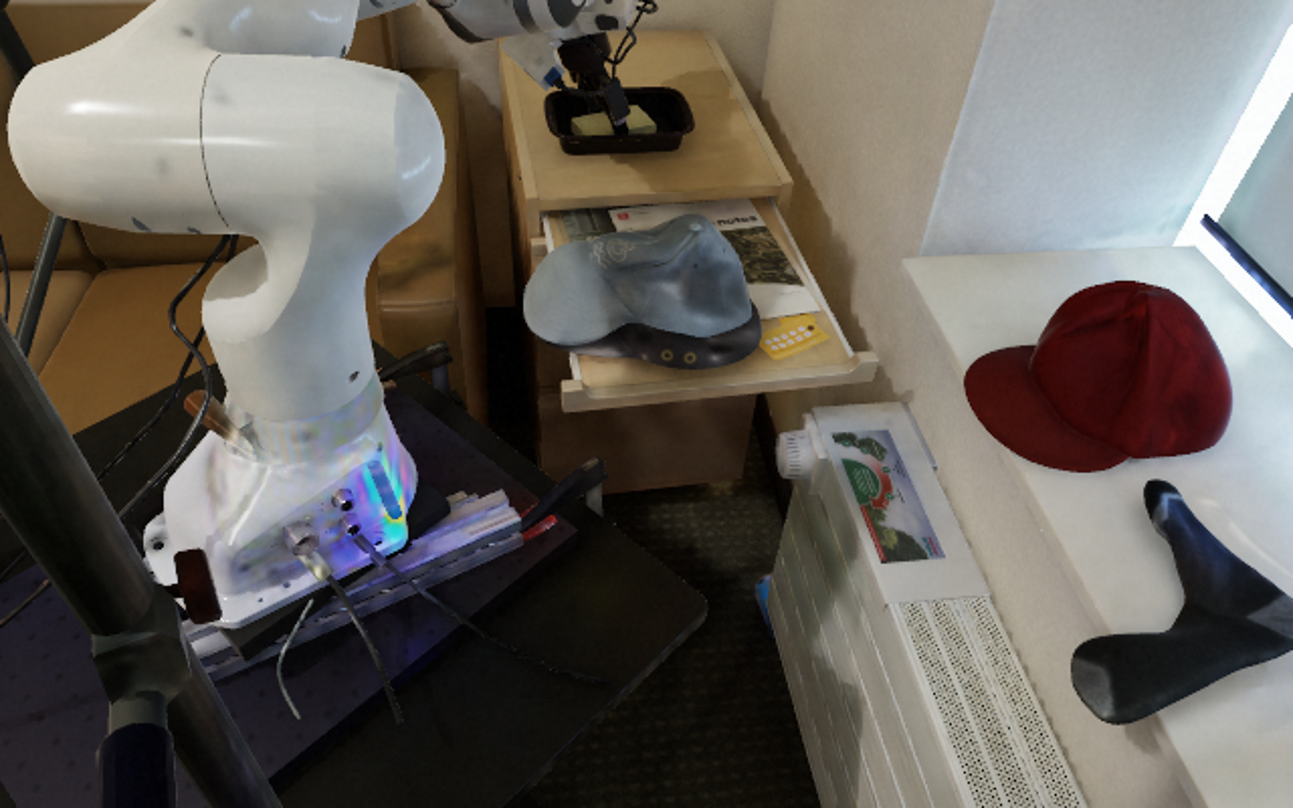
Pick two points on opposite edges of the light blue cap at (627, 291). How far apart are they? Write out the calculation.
Real size ≈ 27.1 cm
Opposite edges: (525, 316), (741, 264)
Size in pixels = √((741 − 525)² + (316 − 264)²) = 222 px
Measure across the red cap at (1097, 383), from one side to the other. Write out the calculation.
Real size ≈ 19.0 cm
Opposite edges: (1080, 290), (1113, 466)
Size in pixels = √((1113 − 1080)² + (466 − 290)²) = 179 px
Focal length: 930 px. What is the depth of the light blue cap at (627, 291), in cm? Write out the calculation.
Depth = focal length × real size / size in pixels = 930 × 27.1 / 222 = 113.5 cm
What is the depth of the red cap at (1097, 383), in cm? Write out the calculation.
Depth = focal length × real size / size in pixels = 930 × 19.0 / 179 = 98.7 cm
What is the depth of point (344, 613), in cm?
77.8
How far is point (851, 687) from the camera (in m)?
1.132
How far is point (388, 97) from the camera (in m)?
0.551
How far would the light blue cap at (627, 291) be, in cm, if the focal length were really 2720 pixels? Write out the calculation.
Depth = focal length × real size / size in pixels = 2720 × 27.1 / 222 = 332.0 cm
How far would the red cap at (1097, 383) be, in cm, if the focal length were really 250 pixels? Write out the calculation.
Depth = focal length × real size / size in pixels = 250 × 19.0 / 179 = 26.5 cm
